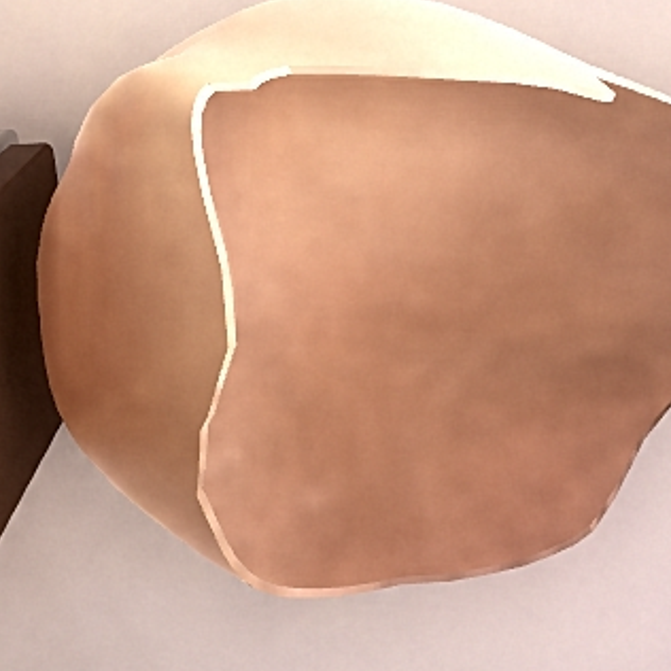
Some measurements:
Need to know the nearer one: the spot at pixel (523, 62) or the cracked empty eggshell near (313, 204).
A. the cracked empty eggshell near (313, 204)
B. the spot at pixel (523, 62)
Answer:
B.
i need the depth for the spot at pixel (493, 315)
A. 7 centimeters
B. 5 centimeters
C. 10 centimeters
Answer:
C.
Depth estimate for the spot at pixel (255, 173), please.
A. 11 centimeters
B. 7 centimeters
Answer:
A.
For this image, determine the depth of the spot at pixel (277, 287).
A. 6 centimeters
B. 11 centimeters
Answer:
B.
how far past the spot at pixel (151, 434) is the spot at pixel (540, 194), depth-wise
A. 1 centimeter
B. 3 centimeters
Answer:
B.
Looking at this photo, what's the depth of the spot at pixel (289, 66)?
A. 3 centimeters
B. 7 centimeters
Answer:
B.
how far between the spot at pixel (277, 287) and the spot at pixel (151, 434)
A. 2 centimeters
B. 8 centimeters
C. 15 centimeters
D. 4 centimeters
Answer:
D.
